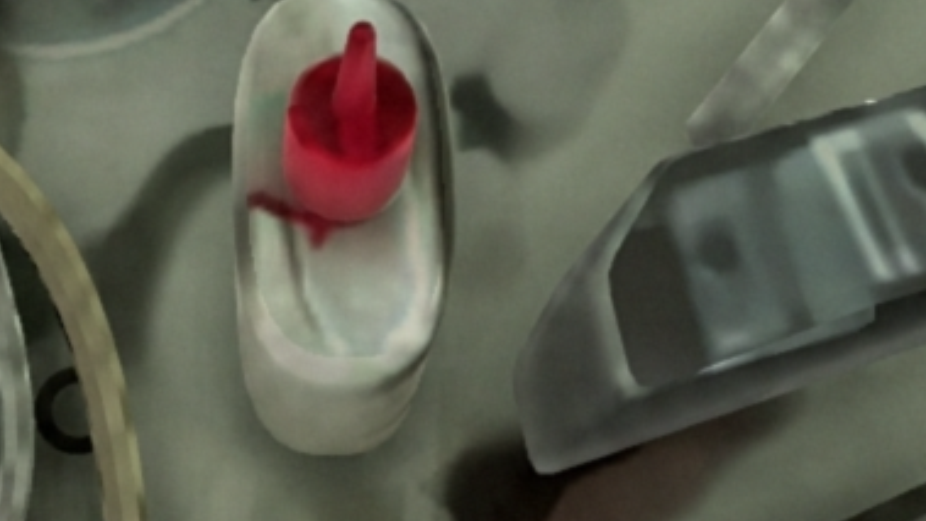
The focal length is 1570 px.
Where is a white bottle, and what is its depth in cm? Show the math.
Location: (350, 377)
Opposite edges: (232, 220), (456, 220)
Span in the image = 456 - 232 = 224 px
True span ≈ 3.0 cm
Depth = focal length * true span / span in the image = 1570 * 3.0 / 224 = 21.0 cm
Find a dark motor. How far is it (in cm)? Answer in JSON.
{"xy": [878, 253], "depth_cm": 19.3}
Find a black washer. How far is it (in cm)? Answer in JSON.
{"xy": [76, 443], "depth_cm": 25.0}
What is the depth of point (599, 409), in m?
0.193
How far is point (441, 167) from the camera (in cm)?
20.9
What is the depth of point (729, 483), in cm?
25.0
